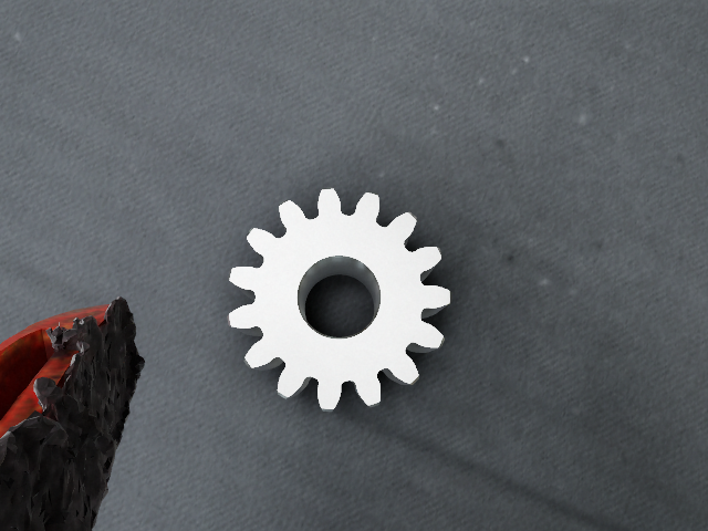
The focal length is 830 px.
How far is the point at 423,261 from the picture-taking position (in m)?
0.157

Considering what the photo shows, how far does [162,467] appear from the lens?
0.176 m

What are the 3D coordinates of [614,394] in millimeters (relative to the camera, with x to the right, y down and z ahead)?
(56, 28, 179)

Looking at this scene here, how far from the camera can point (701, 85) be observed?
189mm

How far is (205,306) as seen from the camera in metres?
0.181

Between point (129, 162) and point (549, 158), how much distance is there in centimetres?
9.4

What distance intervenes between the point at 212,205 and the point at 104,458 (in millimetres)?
112

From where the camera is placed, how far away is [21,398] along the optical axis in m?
0.064

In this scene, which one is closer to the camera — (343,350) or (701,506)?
(343,350)

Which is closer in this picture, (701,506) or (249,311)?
(249,311)

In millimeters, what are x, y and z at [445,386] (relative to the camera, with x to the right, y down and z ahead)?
(20, 26, 179)

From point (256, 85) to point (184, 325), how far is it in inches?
2.21

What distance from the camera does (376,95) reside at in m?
0.188

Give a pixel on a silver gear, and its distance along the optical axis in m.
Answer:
(361, 236), 0.158 m

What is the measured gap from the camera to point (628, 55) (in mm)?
190

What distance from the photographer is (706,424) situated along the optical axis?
179 millimetres

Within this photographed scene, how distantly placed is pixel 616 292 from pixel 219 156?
9.3cm
